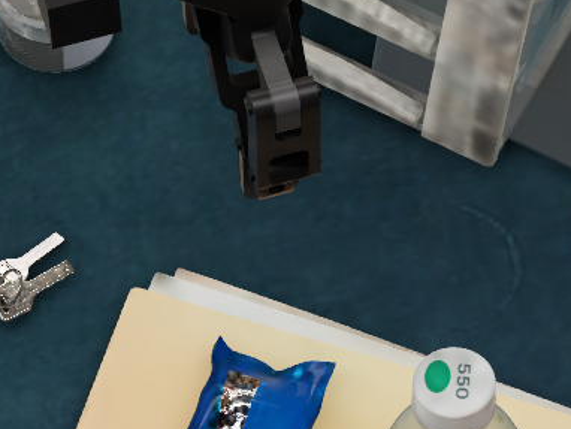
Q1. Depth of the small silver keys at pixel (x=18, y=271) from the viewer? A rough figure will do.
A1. 1.7 metres

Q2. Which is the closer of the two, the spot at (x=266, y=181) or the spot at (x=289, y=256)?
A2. The spot at (x=266, y=181)

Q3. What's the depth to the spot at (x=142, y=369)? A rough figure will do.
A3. 1.7 metres

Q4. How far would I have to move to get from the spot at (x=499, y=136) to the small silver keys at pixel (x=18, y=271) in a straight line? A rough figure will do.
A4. 0.2 metres

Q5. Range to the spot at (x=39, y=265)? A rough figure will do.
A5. 1.7 metres

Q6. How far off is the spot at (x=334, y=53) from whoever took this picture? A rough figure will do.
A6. 1.8 metres

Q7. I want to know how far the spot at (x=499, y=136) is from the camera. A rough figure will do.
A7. 1.7 metres

